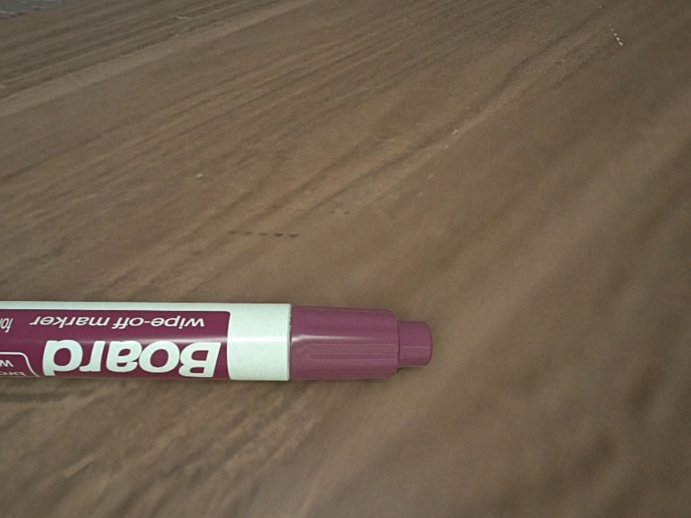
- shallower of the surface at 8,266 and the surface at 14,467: the surface at 14,467
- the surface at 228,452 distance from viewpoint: 96 mm
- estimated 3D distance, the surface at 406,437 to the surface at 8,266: 115 mm
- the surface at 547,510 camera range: 94 mm
